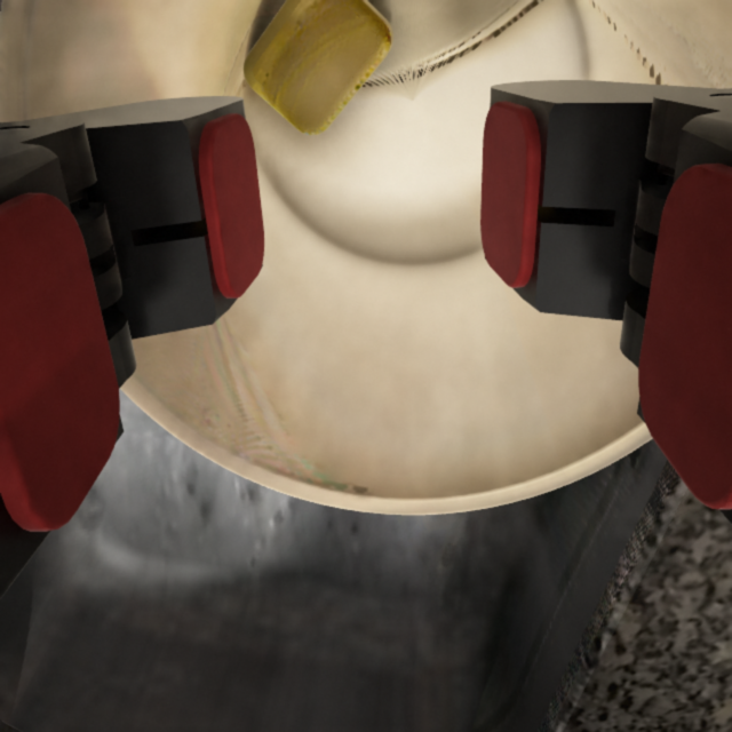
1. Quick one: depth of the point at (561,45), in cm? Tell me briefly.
Somewhere near 28.5 centimetres.
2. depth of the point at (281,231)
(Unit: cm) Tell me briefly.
About 30.2 centimetres.
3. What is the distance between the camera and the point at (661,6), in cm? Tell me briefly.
Maybe 19.1 centimetres.
